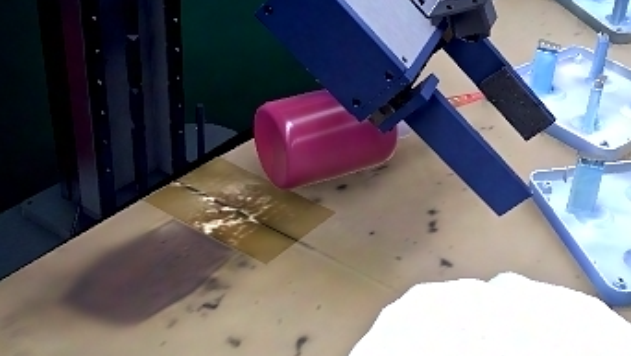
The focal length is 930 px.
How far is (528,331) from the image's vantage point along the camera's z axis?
1.814 ft

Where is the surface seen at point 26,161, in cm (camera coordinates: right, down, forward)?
(-59.5, -3.6, 206.5)

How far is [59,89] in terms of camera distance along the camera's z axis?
3.955 ft

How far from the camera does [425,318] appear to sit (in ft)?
1.83

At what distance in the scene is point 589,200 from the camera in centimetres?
65.6

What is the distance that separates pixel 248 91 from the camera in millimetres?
2358

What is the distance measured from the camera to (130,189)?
1.26 m

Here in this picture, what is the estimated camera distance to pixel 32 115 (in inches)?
87.46

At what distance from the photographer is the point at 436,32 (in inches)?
21.34

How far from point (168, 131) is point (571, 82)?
596 millimetres

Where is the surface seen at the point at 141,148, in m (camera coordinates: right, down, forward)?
(-0.215, -0.038, 1.219)

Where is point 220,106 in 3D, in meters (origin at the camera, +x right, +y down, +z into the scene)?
(-0.222, -0.173, 2.291)

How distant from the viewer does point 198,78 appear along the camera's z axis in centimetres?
240.2

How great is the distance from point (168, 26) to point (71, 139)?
0.20 m
